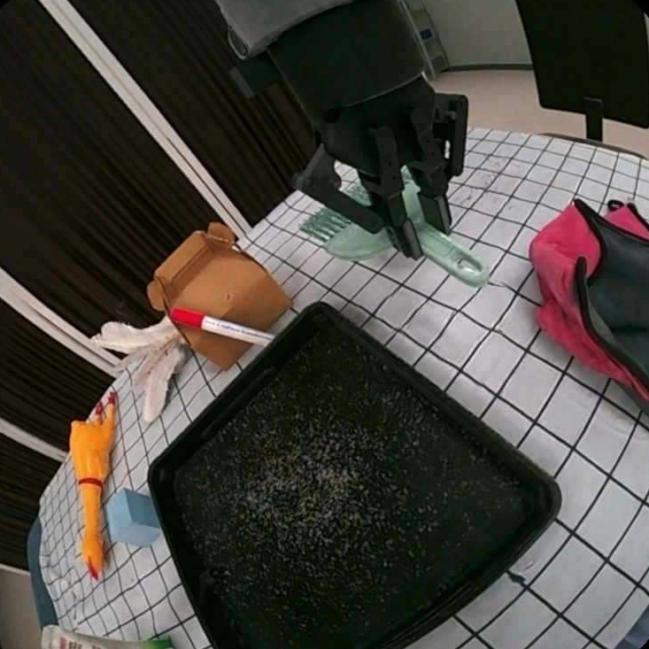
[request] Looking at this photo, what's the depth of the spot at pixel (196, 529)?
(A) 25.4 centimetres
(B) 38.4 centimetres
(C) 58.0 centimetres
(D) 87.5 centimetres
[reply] A
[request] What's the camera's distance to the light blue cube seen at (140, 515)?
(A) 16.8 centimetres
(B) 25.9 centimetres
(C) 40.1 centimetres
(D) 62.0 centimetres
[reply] B
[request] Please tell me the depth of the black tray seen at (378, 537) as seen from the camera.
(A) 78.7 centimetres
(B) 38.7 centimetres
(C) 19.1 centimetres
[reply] C
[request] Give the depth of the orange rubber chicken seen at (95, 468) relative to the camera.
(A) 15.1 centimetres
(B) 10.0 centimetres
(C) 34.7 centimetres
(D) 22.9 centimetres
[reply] C
